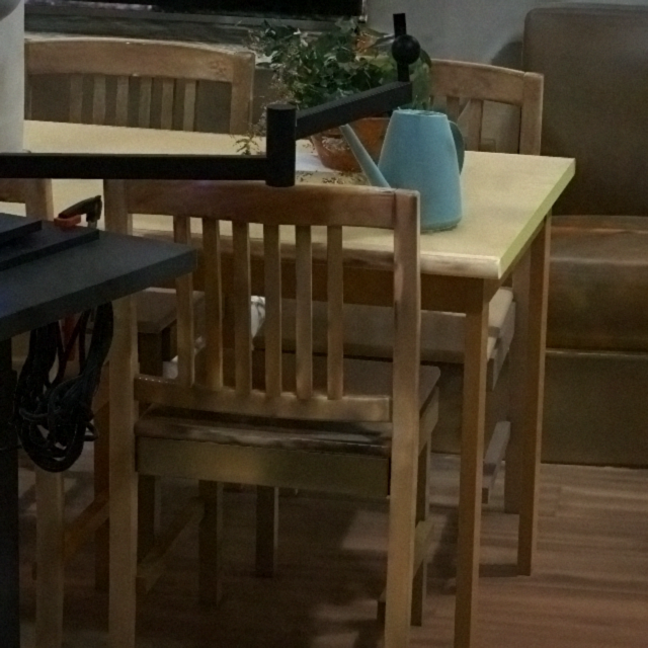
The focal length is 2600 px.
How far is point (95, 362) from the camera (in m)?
3.577
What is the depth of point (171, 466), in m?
3.951
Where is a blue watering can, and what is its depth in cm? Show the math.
Position in the image: (429, 139)
Opposite edges: (394, 110), (428, 230)
Span in pixels = sqrt((428 - 394)**2 + (230 - 110)**2) = 125 px
True span ~ 18.8 cm
Depth = focal length * true span / span in pixels = 2600 * 18.8 / 125 = 391.0 cm
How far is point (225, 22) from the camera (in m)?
5.919
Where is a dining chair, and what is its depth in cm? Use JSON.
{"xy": [261, 400], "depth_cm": 386.6}
